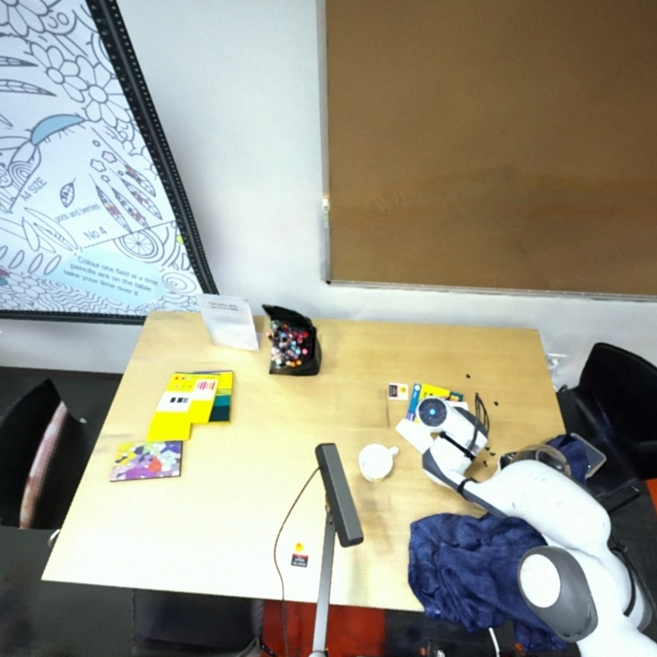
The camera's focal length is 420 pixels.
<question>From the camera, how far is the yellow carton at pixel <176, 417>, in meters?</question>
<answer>1.35m</answer>
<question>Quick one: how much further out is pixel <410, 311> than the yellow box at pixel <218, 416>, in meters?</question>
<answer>0.24m</answer>
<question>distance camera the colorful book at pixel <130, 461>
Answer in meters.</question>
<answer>1.28m</answer>
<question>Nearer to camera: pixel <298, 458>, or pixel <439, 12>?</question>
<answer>pixel <439, 12></answer>
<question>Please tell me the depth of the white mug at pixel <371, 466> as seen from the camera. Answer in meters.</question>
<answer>1.28m</answer>
